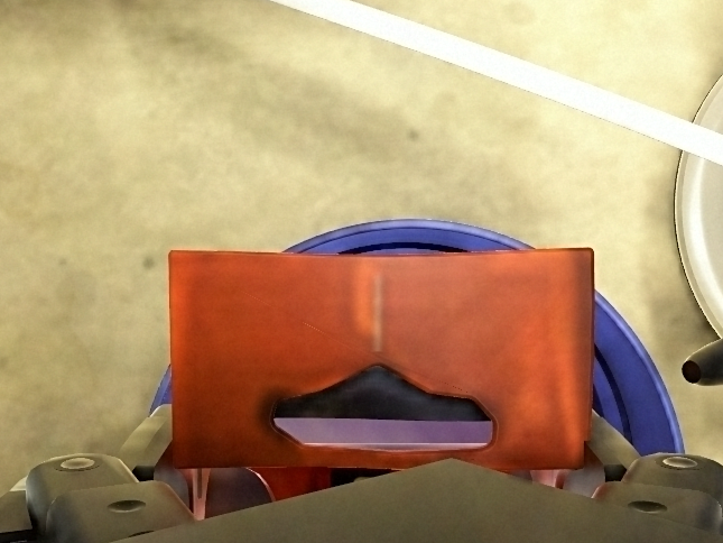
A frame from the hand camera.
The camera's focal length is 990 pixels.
Operator: how far away is the marker pen at x=706, y=367 from the surface at x=33, y=537
Answer in mm.
Robot: about 100 mm
Operator: What distance is the surface at x=68, y=104 from the camera at, in mm?
Robot: about 242 mm
Operator: Depth of the marker pen at x=706, y=367 from the viewer, in mm?
Robot: about 153 mm
Operator: distance the surface at x=68, y=104 and the surface at x=295, y=120
Answer in mm.
Robot: about 56 mm
Operator: How far away does the surface at x=380, y=178 sit from the point where this was shot, in mm?
Robot: about 241 mm
Operator: the surface at x=277, y=65 further from lens than the surface at x=33, y=537
Yes or no?
Robot: yes
Operator: What is the depth value of the surface at x=295, y=120, in mm?
Robot: about 242 mm
